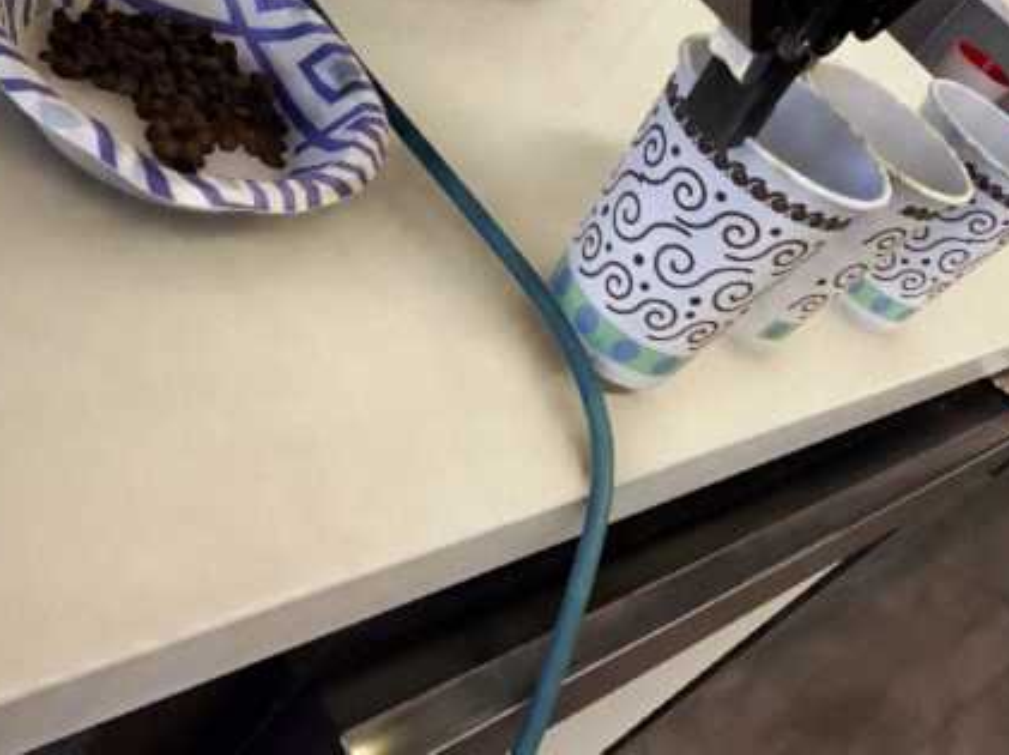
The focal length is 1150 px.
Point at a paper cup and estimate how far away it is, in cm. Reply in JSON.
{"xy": [705, 248], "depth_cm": 38.4}
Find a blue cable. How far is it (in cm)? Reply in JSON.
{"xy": [581, 571], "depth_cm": 38.6}
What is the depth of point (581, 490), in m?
0.40
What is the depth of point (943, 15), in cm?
157.8
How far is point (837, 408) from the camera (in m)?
0.53
